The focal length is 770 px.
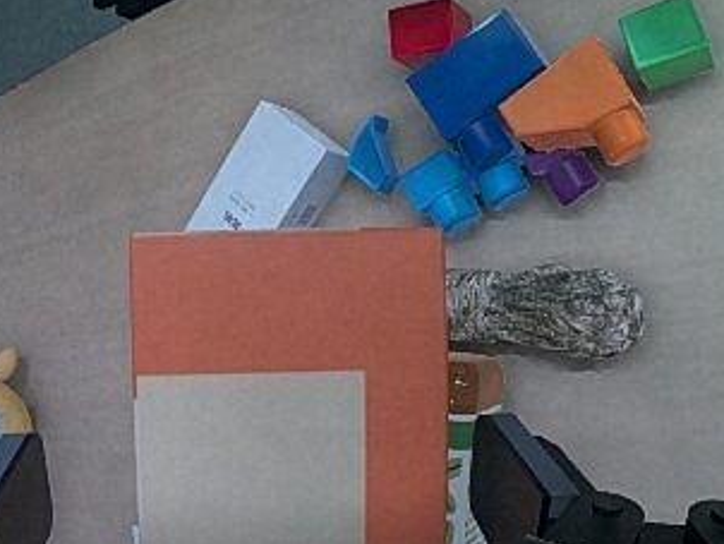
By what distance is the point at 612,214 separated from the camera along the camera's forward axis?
390 mm

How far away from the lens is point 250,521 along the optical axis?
5.27 inches

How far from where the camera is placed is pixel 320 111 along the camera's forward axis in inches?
19.01

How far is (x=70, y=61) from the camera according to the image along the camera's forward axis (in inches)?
24.05

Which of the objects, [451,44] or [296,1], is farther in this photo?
[296,1]

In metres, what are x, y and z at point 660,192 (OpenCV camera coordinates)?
(0.154, -0.043, 0.378)

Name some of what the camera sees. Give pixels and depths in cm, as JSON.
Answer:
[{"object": "orange block", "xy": [569, 101], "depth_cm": 36.3}, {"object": "green block", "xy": [677, 32], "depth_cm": 33.7}, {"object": "light blue block", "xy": [435, 180], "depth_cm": 40.7}, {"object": "blue building block", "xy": [495, 56], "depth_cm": 38.3}]

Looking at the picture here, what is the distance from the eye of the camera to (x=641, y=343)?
1.247 ft

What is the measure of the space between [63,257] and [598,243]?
1.397ft

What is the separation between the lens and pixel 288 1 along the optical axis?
19.59 inches

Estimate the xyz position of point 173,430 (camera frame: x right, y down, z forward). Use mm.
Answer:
(-33, 28, 133)

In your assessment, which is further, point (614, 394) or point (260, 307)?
point (614, 394)

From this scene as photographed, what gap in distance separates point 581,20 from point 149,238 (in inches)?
13.25

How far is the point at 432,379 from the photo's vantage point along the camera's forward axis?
140 millimetres

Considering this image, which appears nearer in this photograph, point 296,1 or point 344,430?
point 344,430

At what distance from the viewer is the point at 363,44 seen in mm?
468

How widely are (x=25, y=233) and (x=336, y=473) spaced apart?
581 mm

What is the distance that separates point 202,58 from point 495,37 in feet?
0.78
